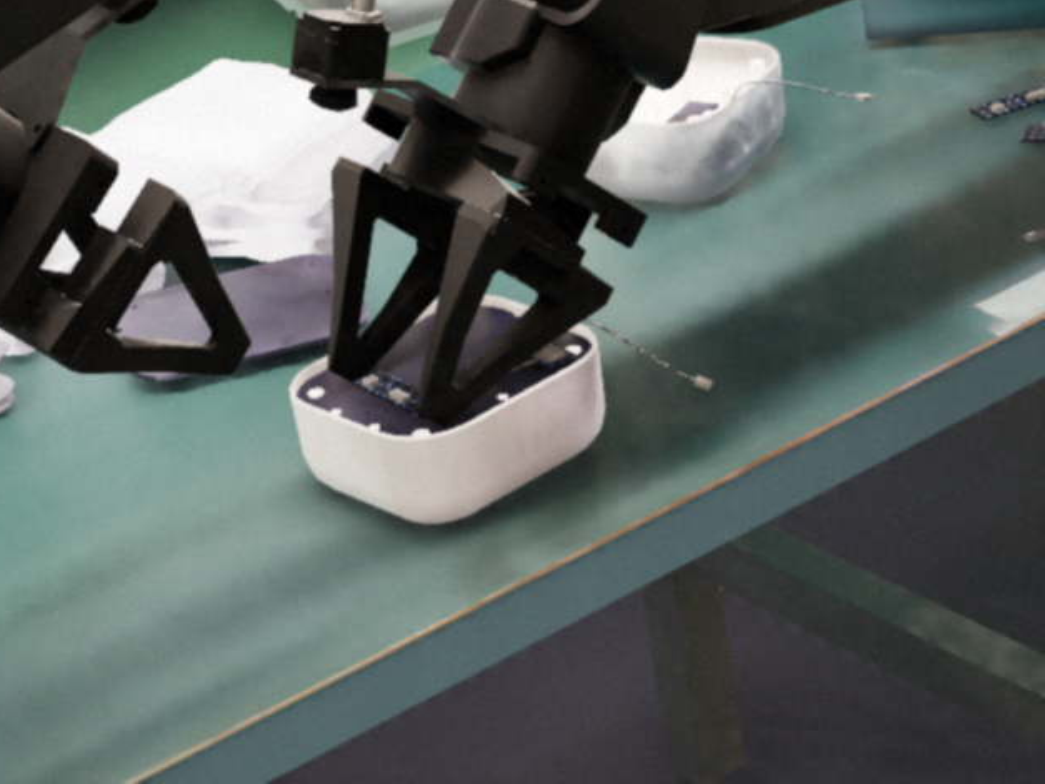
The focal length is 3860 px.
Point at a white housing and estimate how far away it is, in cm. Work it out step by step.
Location: (522, 446)
Edge pixels: (302, 449), (604, 411)
Size in the image = √((604 − 302)² + (449 − 411)²) = 304 px
Actual size ≈ 11.3 cm
Distance = focal length × actual size / size in the image = 3860 × 11.3 / 304 = 143.5 cm
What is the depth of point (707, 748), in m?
2.670
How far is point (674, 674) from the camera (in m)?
2.653
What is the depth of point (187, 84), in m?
1.707
